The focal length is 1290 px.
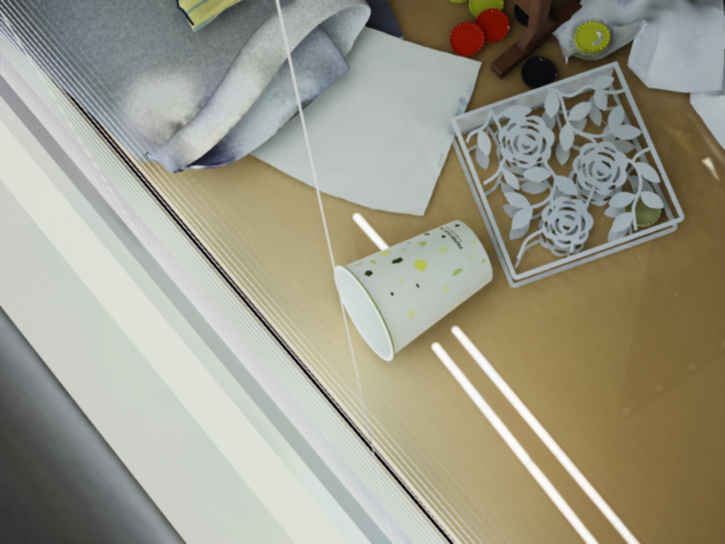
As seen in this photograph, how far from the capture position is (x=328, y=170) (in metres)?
1.13

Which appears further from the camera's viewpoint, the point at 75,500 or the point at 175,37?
the point at 175,37

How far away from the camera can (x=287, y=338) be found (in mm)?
1095

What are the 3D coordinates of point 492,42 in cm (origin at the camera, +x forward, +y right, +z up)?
(116.8, 11.8, 20.9)

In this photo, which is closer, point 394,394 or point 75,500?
point 75,500

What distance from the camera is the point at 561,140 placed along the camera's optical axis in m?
1.10

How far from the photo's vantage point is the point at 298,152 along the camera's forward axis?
1.14 metres

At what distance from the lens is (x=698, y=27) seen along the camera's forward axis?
1139 mm

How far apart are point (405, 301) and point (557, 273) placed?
157 mm

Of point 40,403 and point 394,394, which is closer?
point 40,403

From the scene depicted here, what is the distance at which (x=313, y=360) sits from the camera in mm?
1088

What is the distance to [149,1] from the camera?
1.10 meters

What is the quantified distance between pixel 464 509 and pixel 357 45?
42.5cm

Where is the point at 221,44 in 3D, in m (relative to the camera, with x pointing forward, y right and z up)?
(1.086, -0.119, 0.192)

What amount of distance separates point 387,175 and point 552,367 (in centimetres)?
22.1

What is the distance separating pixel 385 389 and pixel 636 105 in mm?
327

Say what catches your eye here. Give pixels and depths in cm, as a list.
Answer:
- red disc [464,45]: 116.7 cm
- yellow disc [581,37]: 116.0 cm

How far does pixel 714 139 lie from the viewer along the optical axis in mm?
1135
